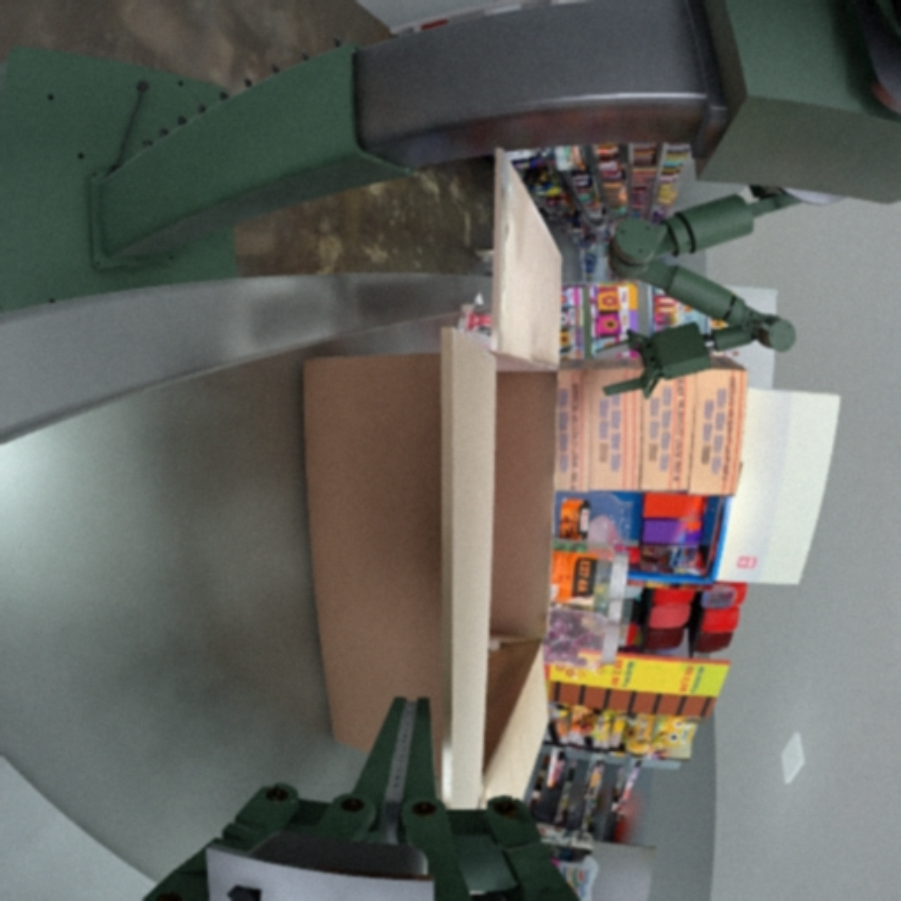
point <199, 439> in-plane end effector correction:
left: 11.2cm, then up: 11.9cm
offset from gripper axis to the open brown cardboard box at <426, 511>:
right: 0.2cm, then up: 8.2cm
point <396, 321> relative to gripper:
left: 2.7cm, then up: 22.6cm, then forward: 18.2cm
